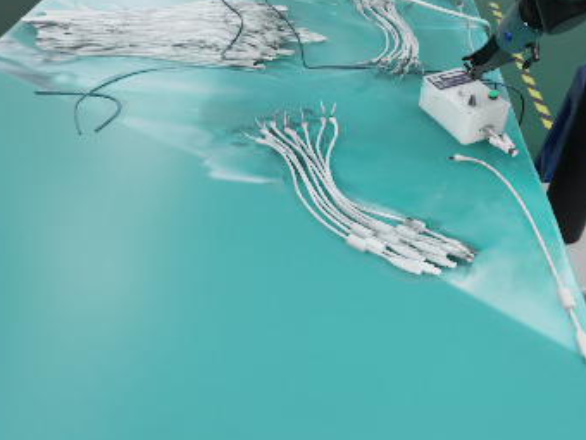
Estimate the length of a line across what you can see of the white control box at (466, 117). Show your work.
Real span ≈ 10.9 cm
Endpoints: (453, 135), (490, 89)
Apparent span = √((490 - 453)² + (135 - 89)²) = 59 px
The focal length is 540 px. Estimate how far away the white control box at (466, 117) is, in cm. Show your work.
Depth = focal length · real span / apparent span = 540 · 10.9 / 59 = 99.8 cm
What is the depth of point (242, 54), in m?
1.204
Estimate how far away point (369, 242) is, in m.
0.790
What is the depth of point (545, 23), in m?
0.691
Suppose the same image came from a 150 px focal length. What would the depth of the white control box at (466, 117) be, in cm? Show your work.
Depth = focal length · real span / apparent span = 150 · 10.9 / 59 = 27.7 cm
